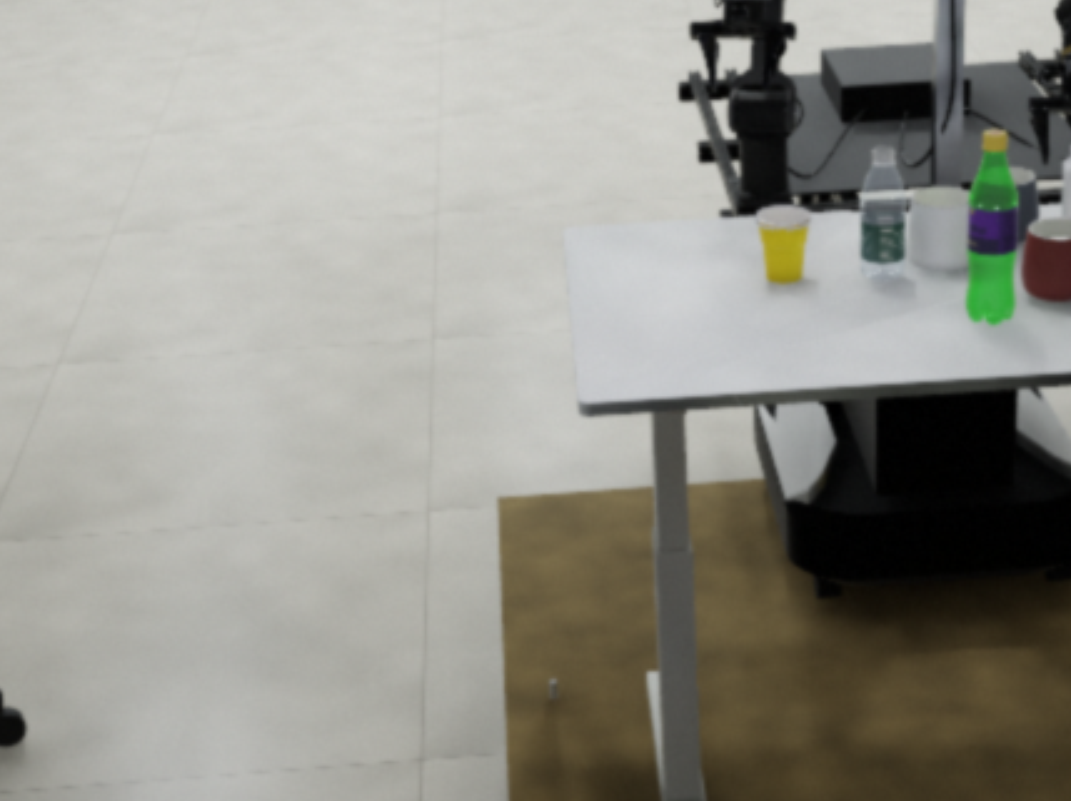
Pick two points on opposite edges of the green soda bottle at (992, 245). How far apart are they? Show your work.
Real span ~ 21.8 cm
Opposite edges: (992, 152), (992, 324)
Span in the image = 324 - 152 = 172 px
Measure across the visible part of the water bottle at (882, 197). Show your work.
Real span ~ 17.6 cm
Opposite edges: (882, 147), (882, 279)
Span in the image = 279 - 147 = 132 px
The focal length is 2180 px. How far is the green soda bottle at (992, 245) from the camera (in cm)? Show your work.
Depth = focal length * real span / span in the image = 2180 * 21.8 / 172 = 276.3 cm
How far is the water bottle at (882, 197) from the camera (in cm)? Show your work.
Depth = focal length * real span / span in the image = 2180 * 17.6 / 132 = 290.7 cm
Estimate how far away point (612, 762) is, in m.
3.215
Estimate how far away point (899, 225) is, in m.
2.848
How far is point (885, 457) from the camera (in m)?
3.524
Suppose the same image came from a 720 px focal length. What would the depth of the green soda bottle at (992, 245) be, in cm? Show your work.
Depth = focal length * real span / span in the image = 720 * 21.8 / 172 = 91.3 cm
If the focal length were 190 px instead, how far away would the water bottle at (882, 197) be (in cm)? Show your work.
Depth = focal length * real span / span in the image = 190 * 17.6 / 132 = 25.3 cm
